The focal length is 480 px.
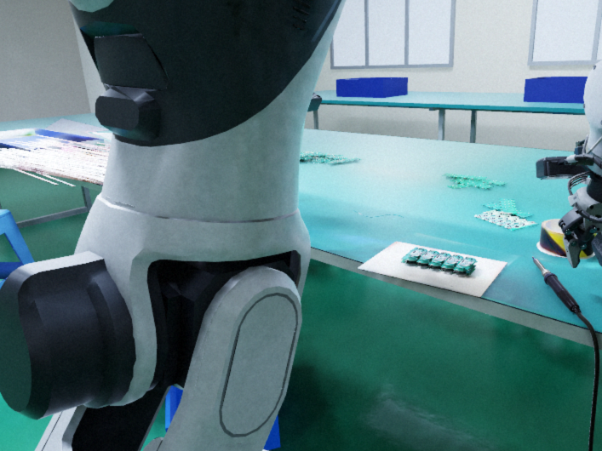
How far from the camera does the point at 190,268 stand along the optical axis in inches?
20.47

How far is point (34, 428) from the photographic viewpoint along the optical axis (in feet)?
5.27

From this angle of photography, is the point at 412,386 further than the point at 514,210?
Yes

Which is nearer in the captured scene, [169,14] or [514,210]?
[169,14]

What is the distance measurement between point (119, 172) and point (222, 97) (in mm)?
143

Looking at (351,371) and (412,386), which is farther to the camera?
(351,371)

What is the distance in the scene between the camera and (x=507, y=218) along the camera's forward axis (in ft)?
3.19

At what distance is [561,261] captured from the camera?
2.491 ft

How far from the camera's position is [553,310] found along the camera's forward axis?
618mm

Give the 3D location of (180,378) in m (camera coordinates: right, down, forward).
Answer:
(-0.124, 0.159, 0.515)

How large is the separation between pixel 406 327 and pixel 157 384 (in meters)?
1.62

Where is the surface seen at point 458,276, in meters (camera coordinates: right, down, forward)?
(0.244, 0.080, 0.727)

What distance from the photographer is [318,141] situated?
80.87 inches

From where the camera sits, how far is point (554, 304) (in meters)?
0.63

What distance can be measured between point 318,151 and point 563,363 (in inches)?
46.96

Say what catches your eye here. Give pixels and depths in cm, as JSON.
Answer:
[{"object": "circuit board panel", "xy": [467, 263], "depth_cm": 73.2}, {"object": "black handled soldering iron", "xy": [550, 276], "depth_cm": 67.3}, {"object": "white work mat", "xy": [426, 275], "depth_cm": 74.0}]

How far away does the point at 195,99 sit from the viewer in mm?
446

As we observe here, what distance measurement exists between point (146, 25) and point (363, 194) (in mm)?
855
